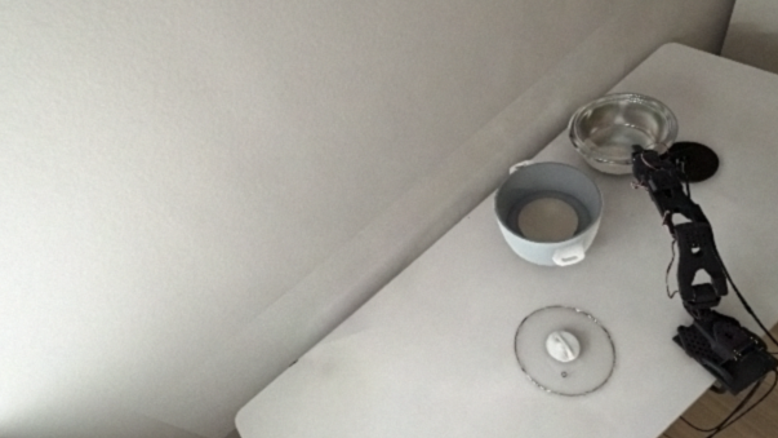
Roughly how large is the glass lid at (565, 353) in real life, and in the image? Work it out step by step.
Real span ≈ 19.0 cm
Opposite edges: (565, 306), (565, 395)
Span in pixels = 395 - 306 = 89 px
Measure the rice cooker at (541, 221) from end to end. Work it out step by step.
Real span ≈ 23.5 cm
Opposite edges: (523, 258), (569, 165)
Span in pixels = √((569 - 523)² + (258 - 165)²) = 104 px
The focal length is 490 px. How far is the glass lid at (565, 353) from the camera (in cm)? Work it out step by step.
Distance = focal length · real span / span in pixels = 490 · 19.0 / 89 = 104.6 cm
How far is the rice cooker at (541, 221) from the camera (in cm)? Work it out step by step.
Distance = focal length · real span / span in pixels = 490 · 23.5 / 104 = 110.7 cm
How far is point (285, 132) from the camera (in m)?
0.85
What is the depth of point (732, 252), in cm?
103.0
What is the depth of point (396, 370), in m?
1.16
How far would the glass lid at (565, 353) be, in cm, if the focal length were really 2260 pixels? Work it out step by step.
Distance = focal length · real span / span in pixels = 2260 · 19.0 / 89 = 482.5 cm
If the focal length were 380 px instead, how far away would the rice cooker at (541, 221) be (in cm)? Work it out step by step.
Distance = focal length · real span / span in pixels = 380 · 23.5 / 104 = 85.9 cm
